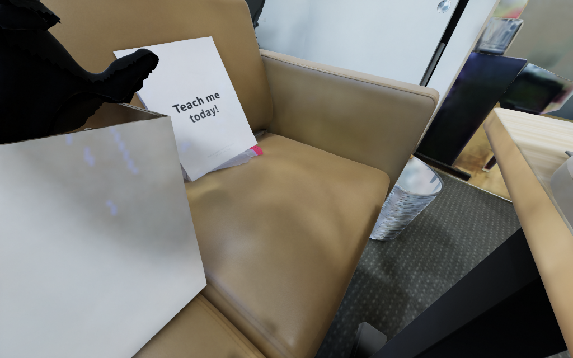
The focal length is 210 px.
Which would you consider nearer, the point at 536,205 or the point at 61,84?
the point at 536,205

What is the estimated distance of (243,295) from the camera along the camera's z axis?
0.329 metres

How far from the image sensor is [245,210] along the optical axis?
433mm

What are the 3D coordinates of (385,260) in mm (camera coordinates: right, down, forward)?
(443, 365, 934)

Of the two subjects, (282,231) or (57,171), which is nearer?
(57,171)

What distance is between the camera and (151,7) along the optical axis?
459 millimetres

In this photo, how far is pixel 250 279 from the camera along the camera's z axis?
0.342 metres

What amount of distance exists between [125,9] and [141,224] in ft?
1.563

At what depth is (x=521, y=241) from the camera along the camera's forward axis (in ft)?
0.659

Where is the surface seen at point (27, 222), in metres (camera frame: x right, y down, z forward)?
(-0.177, 0.030, 0.142)

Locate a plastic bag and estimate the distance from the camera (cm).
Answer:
[249,153], 62.4 cm

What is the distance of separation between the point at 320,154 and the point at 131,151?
552 millimetres

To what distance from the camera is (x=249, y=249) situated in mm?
373

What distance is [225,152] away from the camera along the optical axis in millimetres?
580

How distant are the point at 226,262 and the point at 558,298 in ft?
1.180

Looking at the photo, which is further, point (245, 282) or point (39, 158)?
point (245, 282)

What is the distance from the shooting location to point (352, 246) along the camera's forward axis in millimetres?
433

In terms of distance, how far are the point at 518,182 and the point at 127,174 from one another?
32.3 centimetres
